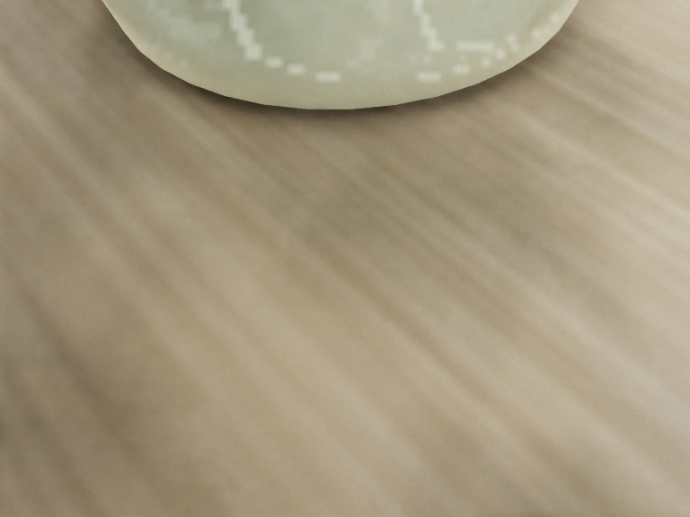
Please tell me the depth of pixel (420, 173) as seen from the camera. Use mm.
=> Approximately 131 millimetres.
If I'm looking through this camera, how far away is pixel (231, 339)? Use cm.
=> It's 11.0 centimetres away.
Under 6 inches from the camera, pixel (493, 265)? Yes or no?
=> Yes
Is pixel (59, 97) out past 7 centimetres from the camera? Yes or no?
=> Yes
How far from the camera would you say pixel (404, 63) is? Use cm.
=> 12.7 centimetres, roughly.
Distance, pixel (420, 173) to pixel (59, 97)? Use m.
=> That's roughly 0.076 metres.
